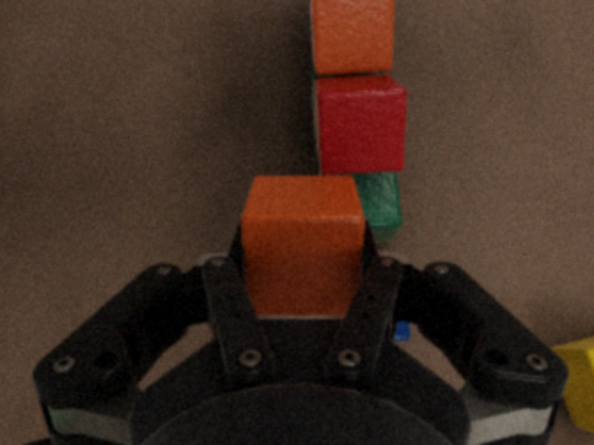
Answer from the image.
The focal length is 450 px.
Input: What's the distance from my viewpoint to the orange block at 337,45?
Output: approximately 270 mm
Input: Estimate the true distance between the spot at pixel 249,229 and the orange block at 337,45.
Output: approximately 153 mm
Input: Camera-to-red block at 348,135 range?
Output: approximately 249 mm
Input: what is distance of the spot at pixel 249,229 to the camera
Output: approximately 175 mm
Input: Tell which is farther away: the spot at pixel 139,335 or the spot at pixel 121,75.
Output: the spot at pixel 121,75
Input: Checking: how far is the spot at pixel 151,133 from my camera right now?
Output: approximately 354 mm
Input: I need to know which of the spot at pixel 227,13 and the spot at pixel 309,399 is farther from the camera.
Output: the spot at pixel 227,13
Input: Estimate the true distance between the spot at pixel 309,399 and the red block at 348,135.
Output: approximately 191 mm
